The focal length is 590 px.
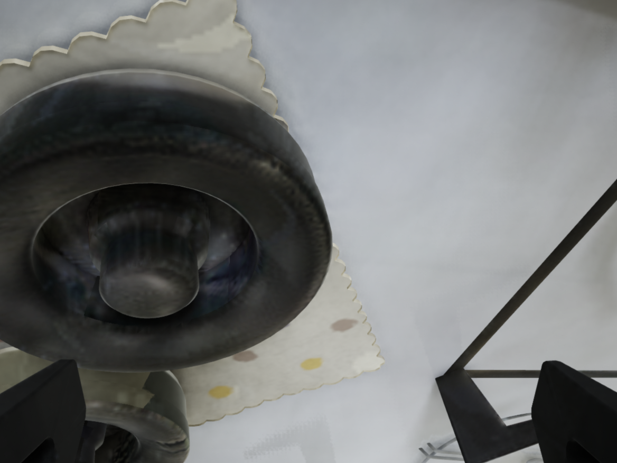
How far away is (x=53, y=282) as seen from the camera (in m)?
0.21

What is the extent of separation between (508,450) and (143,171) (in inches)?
10.86

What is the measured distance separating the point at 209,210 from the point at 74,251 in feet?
0.18

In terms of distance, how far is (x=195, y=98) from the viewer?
0.17 meters

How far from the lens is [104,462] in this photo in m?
0.32

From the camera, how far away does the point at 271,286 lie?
0.712 feet

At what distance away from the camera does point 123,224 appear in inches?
7.48

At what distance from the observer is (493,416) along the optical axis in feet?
1.16

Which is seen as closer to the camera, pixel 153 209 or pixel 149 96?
pixel 149 96

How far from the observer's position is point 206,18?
0.17 meters

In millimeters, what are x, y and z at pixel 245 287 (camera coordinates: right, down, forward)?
(-24, 21, 220)

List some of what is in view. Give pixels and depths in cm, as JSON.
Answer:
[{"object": "black pan stand", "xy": [495, 440], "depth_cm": 34.5}, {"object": "burner cap ring", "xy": [110, 276], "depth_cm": 18.4}]

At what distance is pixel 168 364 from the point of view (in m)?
0.24

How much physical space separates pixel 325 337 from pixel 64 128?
0.648 ft

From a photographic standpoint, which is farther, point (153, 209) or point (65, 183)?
point (153, 209)

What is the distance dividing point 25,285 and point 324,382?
200mm

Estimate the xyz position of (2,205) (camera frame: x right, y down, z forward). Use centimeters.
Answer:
(-8.6, -0.7, 16.3)

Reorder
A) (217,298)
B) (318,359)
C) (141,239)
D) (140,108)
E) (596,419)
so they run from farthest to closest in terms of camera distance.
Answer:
(318,359), (217,298), (141,239), (140,108), (596,419)
